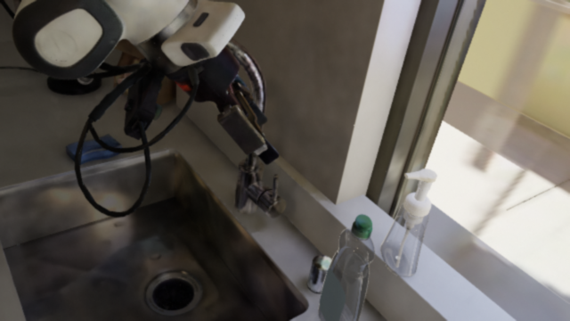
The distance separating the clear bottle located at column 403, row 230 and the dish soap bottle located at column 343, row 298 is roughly 14.1 cm.
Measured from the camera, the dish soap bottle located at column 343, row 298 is 73.7 cm away.
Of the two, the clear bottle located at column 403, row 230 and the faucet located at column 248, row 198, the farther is the faucet.
